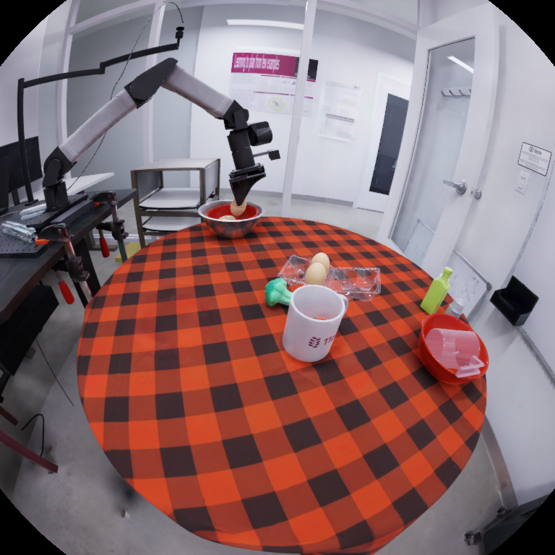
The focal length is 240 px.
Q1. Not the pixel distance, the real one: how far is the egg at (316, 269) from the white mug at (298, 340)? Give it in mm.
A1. around 184 mm

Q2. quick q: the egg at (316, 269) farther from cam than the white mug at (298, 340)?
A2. yes

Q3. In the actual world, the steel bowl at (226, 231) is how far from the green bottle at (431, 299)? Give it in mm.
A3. around 554 mm

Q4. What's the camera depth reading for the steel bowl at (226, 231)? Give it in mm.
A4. around 644 mm

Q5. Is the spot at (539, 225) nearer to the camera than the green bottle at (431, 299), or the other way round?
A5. the green bottle at (431, 299)

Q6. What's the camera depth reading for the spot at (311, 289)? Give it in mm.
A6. around 376 mm

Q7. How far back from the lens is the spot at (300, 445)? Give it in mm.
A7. around 251 mm

